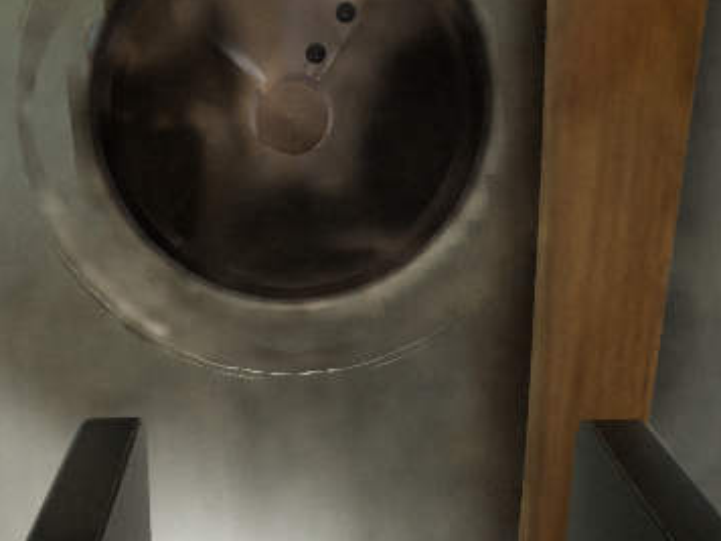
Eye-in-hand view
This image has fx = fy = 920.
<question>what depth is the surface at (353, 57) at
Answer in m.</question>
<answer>0.215 metres.</answer>
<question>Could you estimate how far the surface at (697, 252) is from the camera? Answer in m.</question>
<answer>0.201 metres.</answer>
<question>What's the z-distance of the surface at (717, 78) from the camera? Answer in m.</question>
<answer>0.199 metres.</answer>
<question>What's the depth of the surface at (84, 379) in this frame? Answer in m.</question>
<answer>0.196 metres.</answer>
